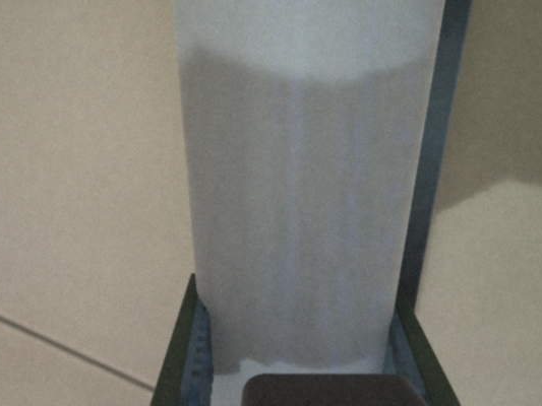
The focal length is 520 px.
Which lies at the greater depth: the spot at (339, 358) or the spot at (386, 90)? Use a full sentence.
Answer: Out of the spot at (339, 358) and the spot at (386, 90), the one further from the camera is the spot at (339, 358).
Which lies at the greater depth: the spot at (516, 72) or the spot at (28, 392)? Use a full sentence.
Answer: Out of the spot at (516, 72) and the spot at (28, 392), the one further from the camera is the spot at (28, 392).
Which lies at the greater depth: the spot at (273, 115) or the spot at (505, 82)? Use a full sentence.
Answer: Out of the spot at (273, 115) and the spot at (505, 82), the one further from the camera is the spot at (505, 82).
